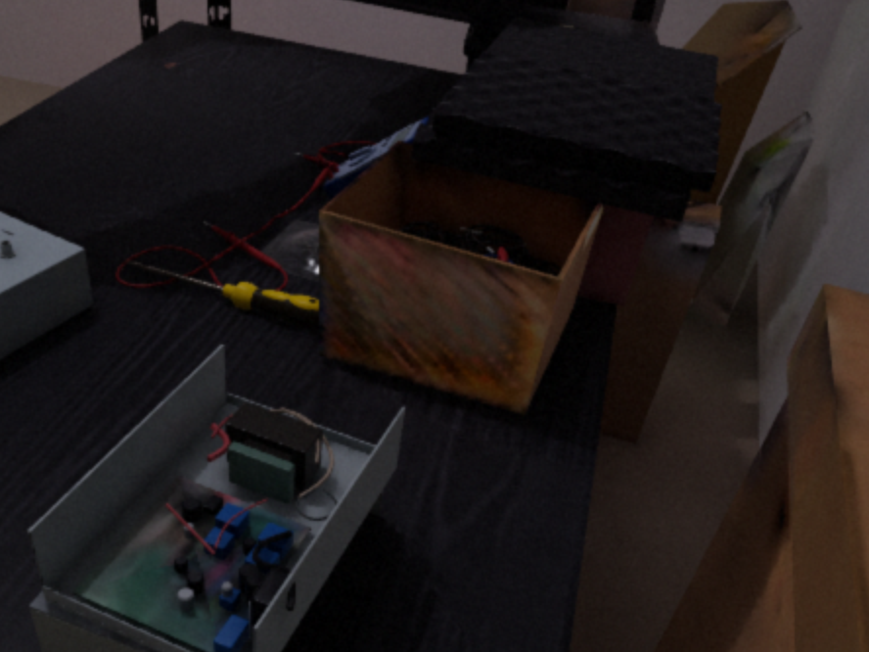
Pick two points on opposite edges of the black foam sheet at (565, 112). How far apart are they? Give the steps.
Physical size ≈ 25.2 cm
Endpoints: (452, 87), (717, 147)
Size in the image = √((717 - 452)² + (147 - 87)²) = 272 px
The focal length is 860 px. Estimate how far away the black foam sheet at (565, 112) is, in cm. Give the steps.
Distance from the camera = focal length × physical size / size in the image = 860 × 25.2 / 272 = 79.7 cm
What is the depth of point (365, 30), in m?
2.780
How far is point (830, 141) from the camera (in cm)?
214.3
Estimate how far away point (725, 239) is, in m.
2.090
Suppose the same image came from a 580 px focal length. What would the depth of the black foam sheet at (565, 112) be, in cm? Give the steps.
Distance from the camera = focal length × physical size / size in the image = 580 × 25.2 / 272 = 53.7 cm
